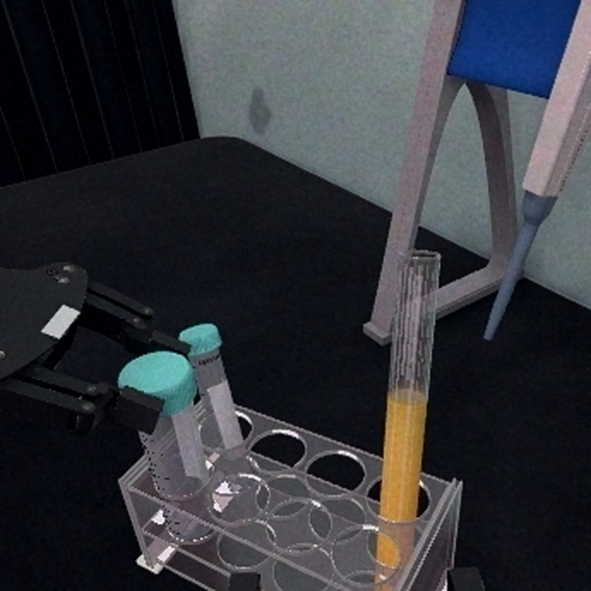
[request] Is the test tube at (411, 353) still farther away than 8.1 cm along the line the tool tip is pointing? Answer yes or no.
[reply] Yes.
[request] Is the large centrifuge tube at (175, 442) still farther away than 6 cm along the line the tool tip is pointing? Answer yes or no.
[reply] Yes.
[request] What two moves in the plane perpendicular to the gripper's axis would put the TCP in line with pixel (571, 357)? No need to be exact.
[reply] The in-plane displacement from the gripper axis to pixel (571, 357) amounts to 19 cm to the right and 6 cm down.
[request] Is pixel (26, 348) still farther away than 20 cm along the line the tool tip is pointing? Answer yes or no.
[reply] No.
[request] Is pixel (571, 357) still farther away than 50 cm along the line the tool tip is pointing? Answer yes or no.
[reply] No.
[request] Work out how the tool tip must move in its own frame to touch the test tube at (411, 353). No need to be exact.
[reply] Using the gripper's own axes, the move from the fingertips to the test tube at (411, 353) is 3 cm to the right, 2 cm up and 12 cm forward.
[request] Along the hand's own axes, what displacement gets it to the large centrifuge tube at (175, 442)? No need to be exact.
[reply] Move 7 cm to the left, 3 cm down and 13 cm forward.
